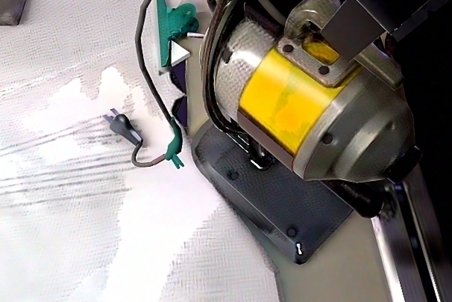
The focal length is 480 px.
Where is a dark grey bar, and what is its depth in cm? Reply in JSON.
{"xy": [4, 14], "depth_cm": 75.5}
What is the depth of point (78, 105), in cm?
69.1
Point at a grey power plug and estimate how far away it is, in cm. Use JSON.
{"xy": [121, 128], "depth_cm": 64.1}
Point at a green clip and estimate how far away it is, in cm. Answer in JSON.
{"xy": [171, 24], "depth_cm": 71.9}
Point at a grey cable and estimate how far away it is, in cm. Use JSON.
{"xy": [171, 151], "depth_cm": 56.1}
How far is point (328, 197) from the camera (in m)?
0.589
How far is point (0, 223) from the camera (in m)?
0.619
